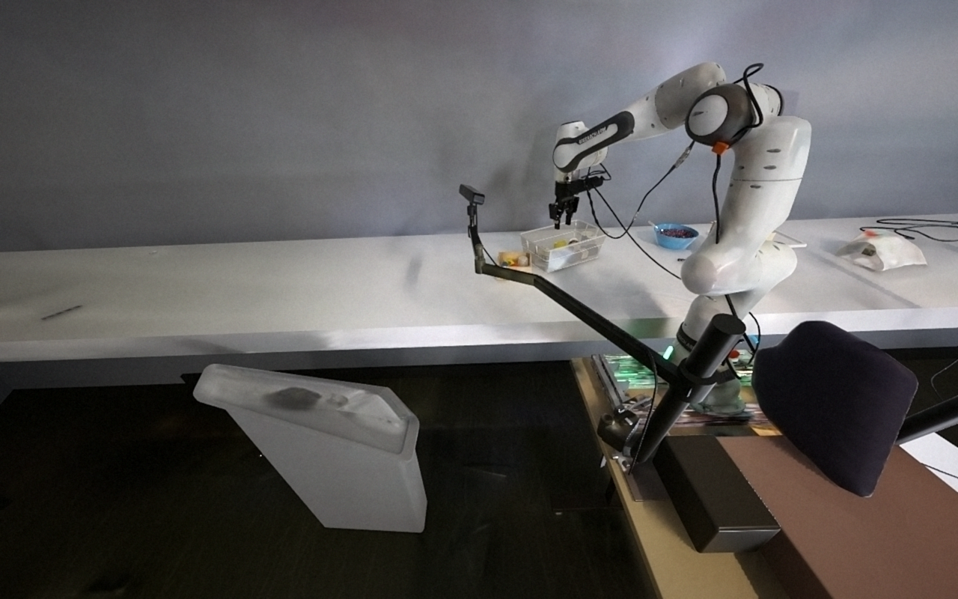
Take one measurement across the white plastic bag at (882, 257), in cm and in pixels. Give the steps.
Physical span ~ 16.0 cm
Endpoints: (878, 271), (890, 232)
Apparent span = sqrt((890 - 878)**2 + (271 - 232)**2) = 41 px
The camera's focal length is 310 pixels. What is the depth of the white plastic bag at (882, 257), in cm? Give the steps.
Distance = focal length * physical span / apparent span = 310 * 16.0 / 41 = 121.0 cm
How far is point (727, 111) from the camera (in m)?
0.570
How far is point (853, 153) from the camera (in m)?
1.411
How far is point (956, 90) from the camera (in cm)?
128.0
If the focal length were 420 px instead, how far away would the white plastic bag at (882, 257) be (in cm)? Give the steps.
Distance = focal length * physical span / apparent span = 420 * 16.0 / 41 = 163.9 cm
